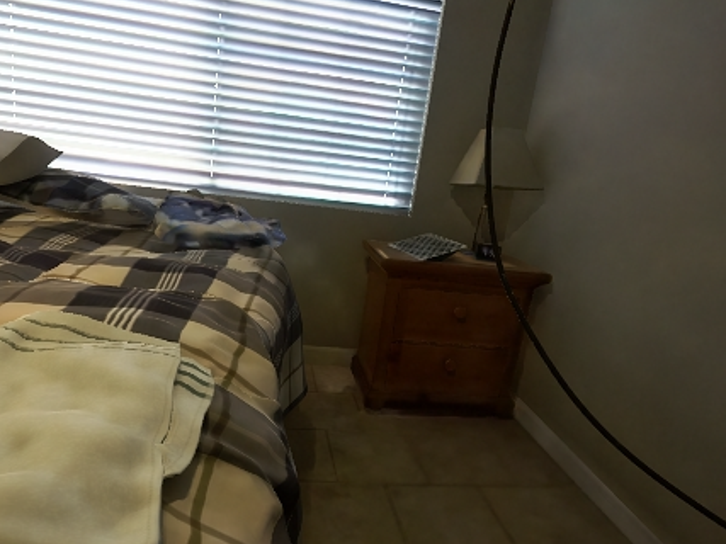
quick check: the nightstand drawer @ 431,317 or the crumpled blue cloth @ 232,225 closer to cam?
1: the nightstand drawer
2: the crumpled blue cloth
=> 2
Which is further off, pixel 432,522 or the checkered flat square @ 431,243?
1: pixel 432,522
2: the checkered flat square @ 431,243
=> 2
Check if pixel 45,378 is closer to camera than pixel 567,529.
1: No
2: Yes
=> 2
Find the distance between pixel 192,437 and the camera.
1: 0.22 m
2: 0.43 m
=> 2
